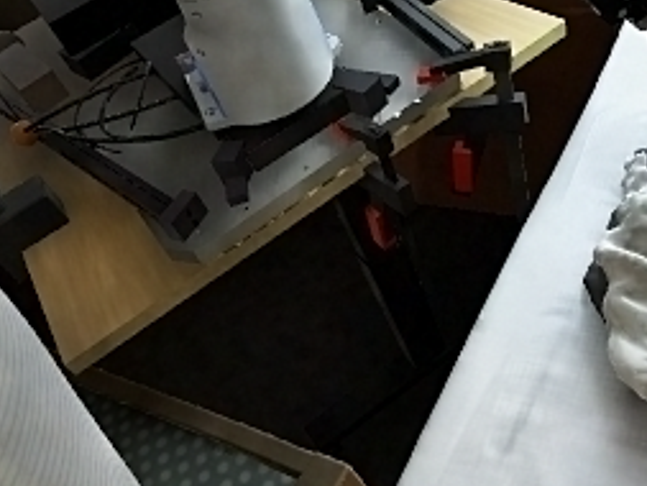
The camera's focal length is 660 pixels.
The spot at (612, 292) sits 546 mm from the camera.
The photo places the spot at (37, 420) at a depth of 427 mm.
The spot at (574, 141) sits 760 mm from the camera.
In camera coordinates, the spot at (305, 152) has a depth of 757 mm.
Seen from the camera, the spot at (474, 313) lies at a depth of 1367 mm.
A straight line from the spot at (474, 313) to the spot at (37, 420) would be 1067 mm long.
